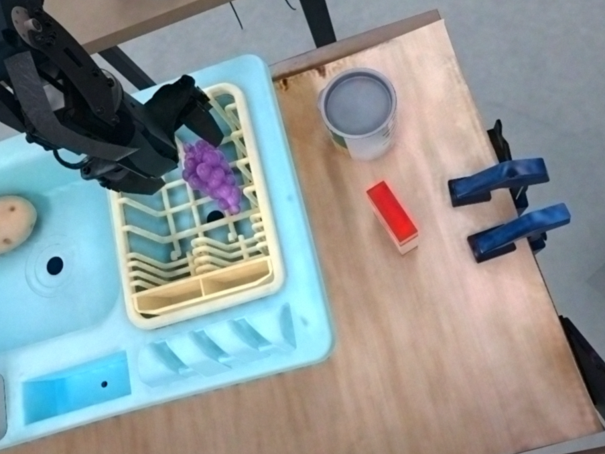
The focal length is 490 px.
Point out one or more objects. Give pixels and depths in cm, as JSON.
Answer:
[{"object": "yellow dish rack", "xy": [197, 290], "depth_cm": 41.8}, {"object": "purple grapes", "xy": [217, 172], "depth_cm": 41.2}, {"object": "blue clamp", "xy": [481, 182], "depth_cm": 39.9}]

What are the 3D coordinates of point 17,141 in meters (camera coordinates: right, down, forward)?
(-0.258, -0.077, 0.453)

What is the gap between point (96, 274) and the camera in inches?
18.52

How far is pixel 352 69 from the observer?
424 mm

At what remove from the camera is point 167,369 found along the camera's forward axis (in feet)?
1.164

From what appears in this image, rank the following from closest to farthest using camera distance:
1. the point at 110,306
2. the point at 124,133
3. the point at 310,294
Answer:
1. the point at 124,133
2. the point at 310,294
3. the point at 110,306

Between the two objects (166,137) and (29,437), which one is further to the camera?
(29,437)

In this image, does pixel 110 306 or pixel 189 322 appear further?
pixel 110 306

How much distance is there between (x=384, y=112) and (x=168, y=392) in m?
0.280

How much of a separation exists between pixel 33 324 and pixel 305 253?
0.287 meters

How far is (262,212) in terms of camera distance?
374 millimetres

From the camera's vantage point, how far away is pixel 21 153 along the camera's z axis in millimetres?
449

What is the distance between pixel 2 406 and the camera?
0.392 meters

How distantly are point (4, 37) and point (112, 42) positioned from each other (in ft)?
1.403

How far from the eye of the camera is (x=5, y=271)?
495 millimetres

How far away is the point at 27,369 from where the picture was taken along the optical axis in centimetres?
39.8

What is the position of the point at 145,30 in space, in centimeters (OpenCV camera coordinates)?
(-19.2, -24.0, 60.6)

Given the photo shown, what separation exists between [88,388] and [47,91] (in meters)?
0.269
